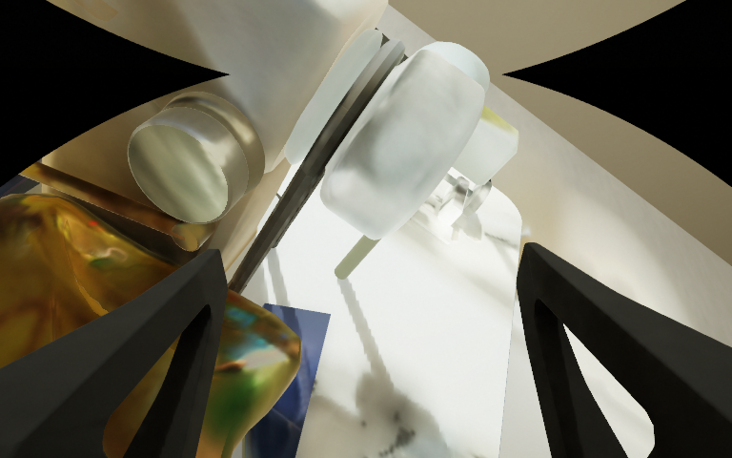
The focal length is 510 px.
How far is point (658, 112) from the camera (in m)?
0.016
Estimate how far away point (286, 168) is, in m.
0.316
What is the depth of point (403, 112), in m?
0.207
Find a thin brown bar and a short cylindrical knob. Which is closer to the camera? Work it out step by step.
Thin brown bar: pixel (90, 192), depth ≈ 25.5 cm
Short cylindrical knob: pixel (182, 146), depth ≈ 20.3 cm
Depths: 20.3 < 25.5
Closer: short cylindrical knob
